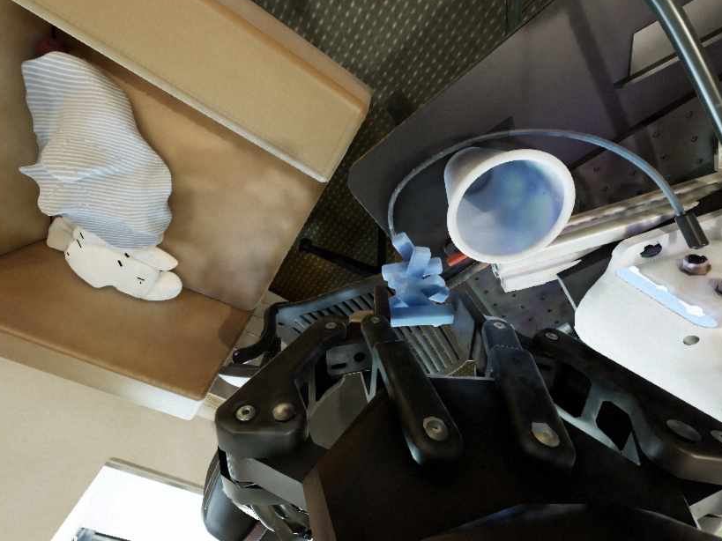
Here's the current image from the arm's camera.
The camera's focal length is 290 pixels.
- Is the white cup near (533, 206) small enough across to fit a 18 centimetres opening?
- yes
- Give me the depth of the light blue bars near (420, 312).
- 16.2 centimetres
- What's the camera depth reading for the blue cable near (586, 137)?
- 22.3 centimetres
